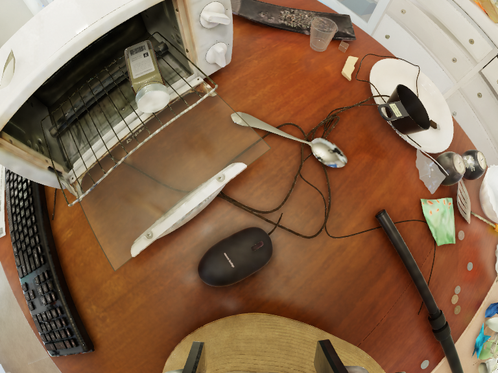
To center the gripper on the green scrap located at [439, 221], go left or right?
Right
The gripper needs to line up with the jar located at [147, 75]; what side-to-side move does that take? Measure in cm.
Left: 13.4 centimeters
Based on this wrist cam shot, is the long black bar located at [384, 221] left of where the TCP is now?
No
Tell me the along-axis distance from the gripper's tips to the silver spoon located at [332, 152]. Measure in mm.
215 millimeters
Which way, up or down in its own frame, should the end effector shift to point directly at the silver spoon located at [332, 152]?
Up
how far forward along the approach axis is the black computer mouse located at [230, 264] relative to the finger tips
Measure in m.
0.152 meters
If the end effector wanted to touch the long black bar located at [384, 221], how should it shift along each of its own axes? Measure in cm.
Right: 19.6 centimeters; up: 4.9 centimeters; forward: 18.6 centimeters
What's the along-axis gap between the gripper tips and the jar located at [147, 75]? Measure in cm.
12.8 centimeters
